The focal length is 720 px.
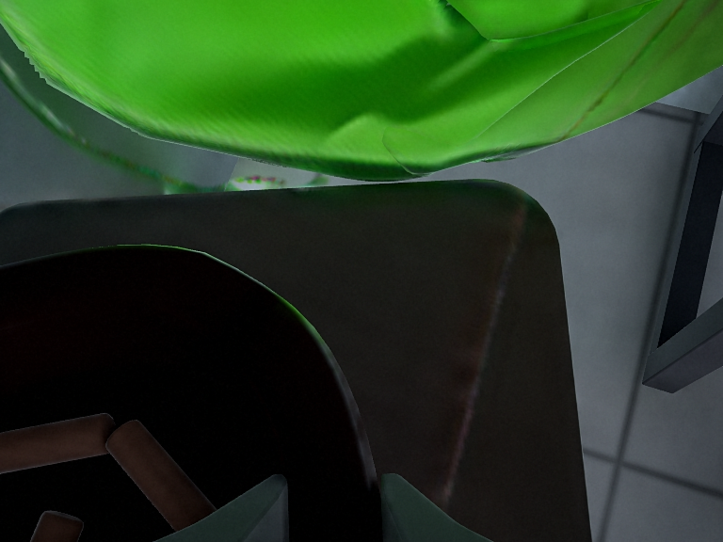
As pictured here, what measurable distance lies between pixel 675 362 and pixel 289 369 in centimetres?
59.5

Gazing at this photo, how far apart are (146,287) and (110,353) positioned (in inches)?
0.80

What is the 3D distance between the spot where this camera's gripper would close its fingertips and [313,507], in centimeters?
1.3

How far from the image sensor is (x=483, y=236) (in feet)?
1.108

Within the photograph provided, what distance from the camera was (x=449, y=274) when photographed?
33.4 centimetres

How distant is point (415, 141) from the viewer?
1.057ft

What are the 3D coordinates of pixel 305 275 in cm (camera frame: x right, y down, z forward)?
(-2.7, 0.2, 34.0)

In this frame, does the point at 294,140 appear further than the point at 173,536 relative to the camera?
Yes

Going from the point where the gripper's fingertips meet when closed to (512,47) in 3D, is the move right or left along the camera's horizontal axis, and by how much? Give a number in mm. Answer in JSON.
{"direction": "right", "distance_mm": 62}

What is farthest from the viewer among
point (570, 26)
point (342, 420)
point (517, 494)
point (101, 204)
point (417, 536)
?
point (101, 204)

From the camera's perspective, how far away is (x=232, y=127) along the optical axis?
0.336m

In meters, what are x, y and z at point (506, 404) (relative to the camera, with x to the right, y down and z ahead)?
(0.063, 0.058, 0.311)

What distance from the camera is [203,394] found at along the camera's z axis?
0.136 meters

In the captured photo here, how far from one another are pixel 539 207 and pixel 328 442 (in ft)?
0.837

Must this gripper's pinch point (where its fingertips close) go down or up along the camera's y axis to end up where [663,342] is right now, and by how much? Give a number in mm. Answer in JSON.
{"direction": "down", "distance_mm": 32}

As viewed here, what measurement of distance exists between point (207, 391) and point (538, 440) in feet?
0.671

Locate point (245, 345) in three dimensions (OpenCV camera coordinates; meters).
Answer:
(-0.019, 0.012, 0.119)

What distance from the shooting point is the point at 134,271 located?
4.77 inches

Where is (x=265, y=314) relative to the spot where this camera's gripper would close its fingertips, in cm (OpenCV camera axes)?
(-1.2, -3.2, 0.4)

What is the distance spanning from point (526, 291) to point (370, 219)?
0.081 meters

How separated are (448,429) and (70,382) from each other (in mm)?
202

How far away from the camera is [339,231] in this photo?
0.345m

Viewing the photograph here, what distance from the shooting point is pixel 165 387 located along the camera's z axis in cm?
13.7

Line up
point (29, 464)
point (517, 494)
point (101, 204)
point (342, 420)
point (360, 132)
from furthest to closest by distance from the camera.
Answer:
point (101, 204), point (360, 132), point (517, 494), point (29, 464), point (342, 420)

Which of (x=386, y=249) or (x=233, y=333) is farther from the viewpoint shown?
(x=386, y=249)

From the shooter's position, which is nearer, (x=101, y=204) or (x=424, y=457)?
(x=424, y=457)

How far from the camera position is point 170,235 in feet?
1.157
